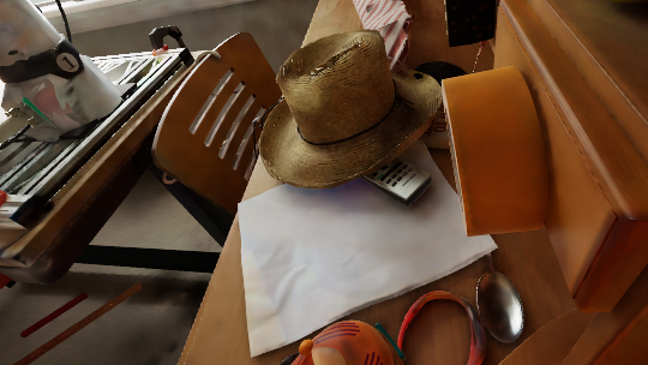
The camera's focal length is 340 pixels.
What depth would a depth sensor at the camera report for the wooden chair at (x=171, y=157) in centimeters? A rough figure will do. 64 cm
What is the distance between the wooden chair at (x=171, y=157) and the towel at (x=387, y=17), measured point to point in centimeters? A rough figure will do. 46 cm
Which would the camera see as farther away: the towel at (x=387, y=17) or the straw hat at (x=310, y=124)? the towel
camera to the tape roll at (x=485, y=159) distance pls
(Unit: centimeters) A rough figure will do. 19 cm
How far is the point at (x=178, y=267) from me, looking through this camera in centimeters? A rough figure will do. 130 cm
